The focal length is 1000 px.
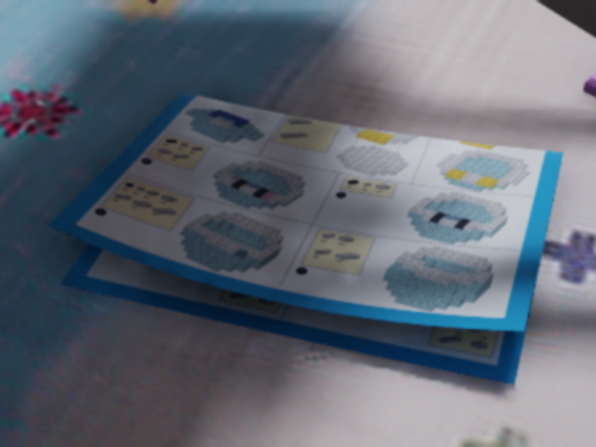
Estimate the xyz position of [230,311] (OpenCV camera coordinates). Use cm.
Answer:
(-1.4, 1.9, 21.3)

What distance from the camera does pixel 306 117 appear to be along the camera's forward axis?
10.35 inches

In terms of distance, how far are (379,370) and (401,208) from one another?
42 millimetres

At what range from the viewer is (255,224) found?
0.222 m

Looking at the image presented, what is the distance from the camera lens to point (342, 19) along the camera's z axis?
29.7 cm

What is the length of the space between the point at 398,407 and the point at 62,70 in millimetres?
146

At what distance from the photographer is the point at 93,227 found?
0.701 feet

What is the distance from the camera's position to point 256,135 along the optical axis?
0.819ft

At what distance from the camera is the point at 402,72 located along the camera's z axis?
27.6cm

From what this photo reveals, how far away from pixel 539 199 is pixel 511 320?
4.4 centimetres

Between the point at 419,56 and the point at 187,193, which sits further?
the point at 419,56

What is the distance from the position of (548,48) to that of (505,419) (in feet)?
0.428

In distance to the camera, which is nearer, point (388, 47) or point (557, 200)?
point (557, 200)

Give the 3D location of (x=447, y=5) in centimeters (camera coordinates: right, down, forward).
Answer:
(4.5, -6.6, 30.1)

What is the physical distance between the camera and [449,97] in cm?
26.7

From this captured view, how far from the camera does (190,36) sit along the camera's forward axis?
293 millimetres

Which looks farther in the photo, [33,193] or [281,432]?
[33,193]

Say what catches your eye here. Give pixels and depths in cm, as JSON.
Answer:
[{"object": "blue edged instruction sheet", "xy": [294, 233], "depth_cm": 22.0}]
